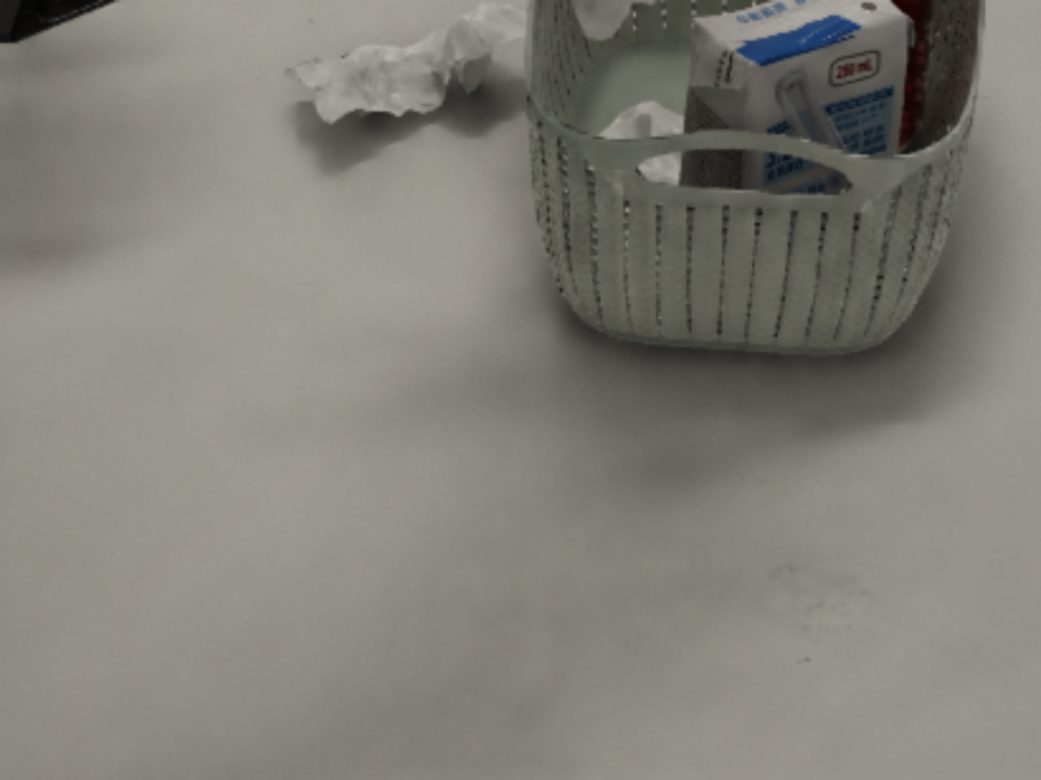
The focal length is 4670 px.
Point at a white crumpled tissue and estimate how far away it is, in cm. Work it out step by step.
Location: (469, 36)
Endpoints: (404, 48), (425, 113)
Size in the image = √((425 − 404)² + (113 − 48)²) = 68 px
Actual size ≈ 2.6 cm
Distance from the camera = focal length × actual size / size in the image = 4670 × 2.6 / 68 = 178.6 cm
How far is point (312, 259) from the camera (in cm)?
161.3
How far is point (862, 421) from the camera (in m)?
1.56
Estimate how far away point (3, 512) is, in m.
1.49
